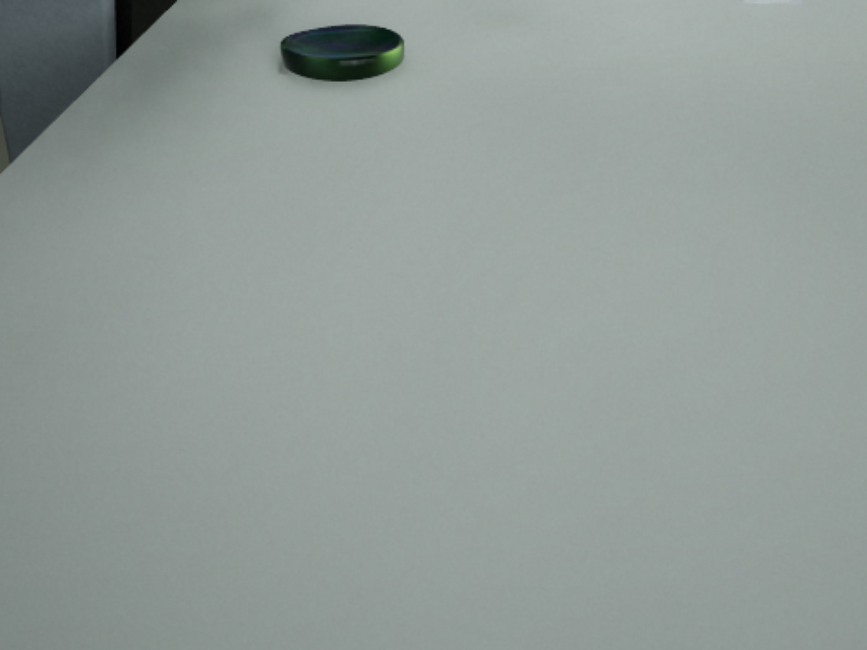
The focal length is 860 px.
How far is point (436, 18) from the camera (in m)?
0.830
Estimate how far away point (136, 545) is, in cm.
32.7
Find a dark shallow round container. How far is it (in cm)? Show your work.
Location: (335, 54)
Endpoints: (281, 52), (403, 52)
Apparent size = 403 - 281 = 122 px
Actual size ≈ 9.9 cm
Distance from the camera = focal length * actual size / apparent size = 860 * 9.9 / 122 = 69.8 cm
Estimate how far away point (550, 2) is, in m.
0.878
